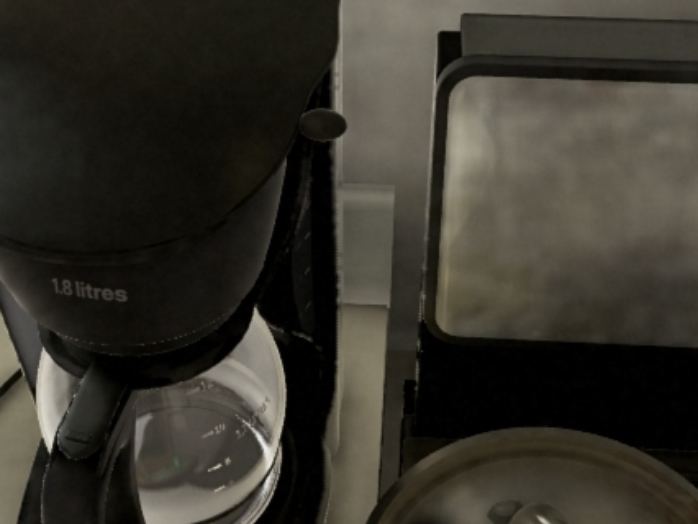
Work out how far pixel [295, 169] is from the camera's viewpoint. Answer in cm. Just the number.
Answer: 57.9
Let me know the depth of pixel [181, 194]. Answer in cm. Just the number.
Answer: 50.4
Depth to pixel [433, 153], please. Answer in cm. Just the number.
Answer: 63.3
Find the distance between pixel [525, 362] and the camera. Answer in cm. Just the number.
Answer: 75.0
Say whether pixel [602, 92] is located less than 140 cm from the camera that shot this.
Answer: Yep.
depth of pixel [628, 488]
Answer in cm. Just the number.
Answer: 62.9
Pixel [513, 493] is how far from the camera (cm)? Just the number.
Answer: 62.0
